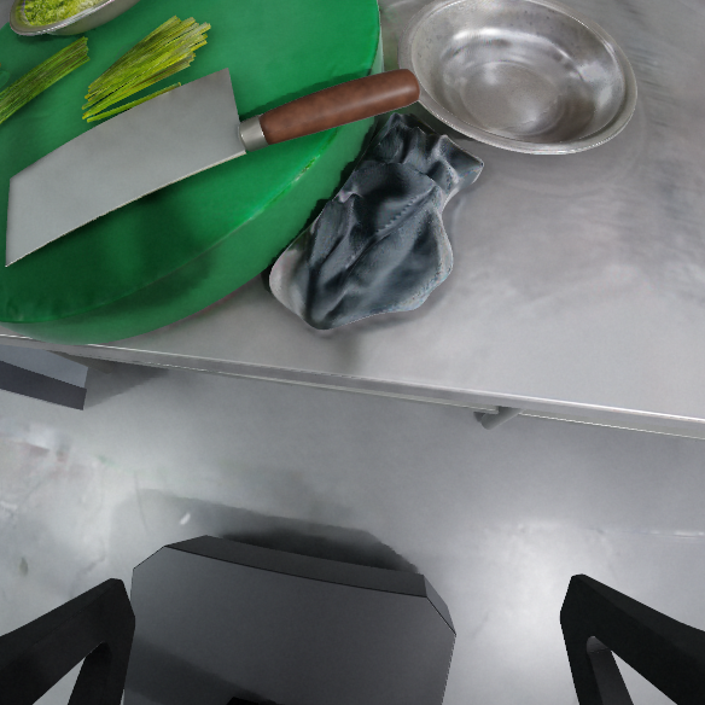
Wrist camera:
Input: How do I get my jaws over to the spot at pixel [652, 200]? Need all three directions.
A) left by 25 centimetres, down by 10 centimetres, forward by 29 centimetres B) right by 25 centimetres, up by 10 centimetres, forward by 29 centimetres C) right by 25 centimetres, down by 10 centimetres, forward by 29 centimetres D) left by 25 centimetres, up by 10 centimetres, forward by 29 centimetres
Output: B)
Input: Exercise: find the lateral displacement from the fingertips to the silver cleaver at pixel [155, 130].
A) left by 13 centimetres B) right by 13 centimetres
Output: A)
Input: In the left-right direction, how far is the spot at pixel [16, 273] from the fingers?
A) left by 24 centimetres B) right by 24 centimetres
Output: A)
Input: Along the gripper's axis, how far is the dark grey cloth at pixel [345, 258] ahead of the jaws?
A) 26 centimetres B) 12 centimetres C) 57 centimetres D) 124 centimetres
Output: A)
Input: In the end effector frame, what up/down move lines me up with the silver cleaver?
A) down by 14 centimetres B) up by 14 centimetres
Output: B)
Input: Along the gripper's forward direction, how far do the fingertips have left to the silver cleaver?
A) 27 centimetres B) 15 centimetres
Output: A)
